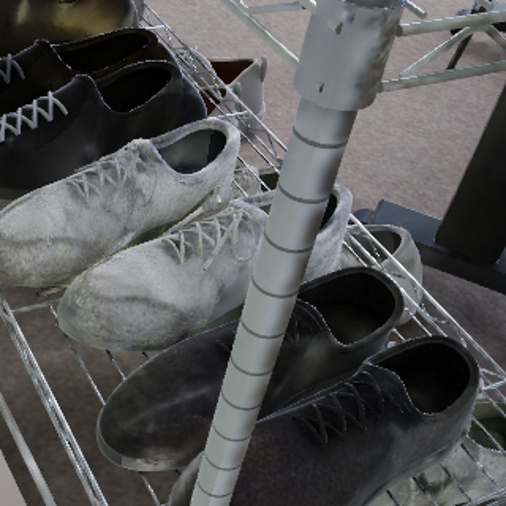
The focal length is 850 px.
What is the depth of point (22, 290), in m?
1.02
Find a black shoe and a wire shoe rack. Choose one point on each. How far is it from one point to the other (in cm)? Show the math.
Black shoe: at (351, 440), depth ≈ 62.1 cm
Wire shoe rack: at (361, 54), depth ≈ 28.4 cm
Gap across the image ≈ 19.5 cm
Depth gap = 62.1 − 28.4 = 33.7 cm
Distance = √(gap across the image² + depth gap²) = √(19.5² + 33.7²) = 38.9 cm
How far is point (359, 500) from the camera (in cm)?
63.0
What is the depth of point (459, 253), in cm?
105.4
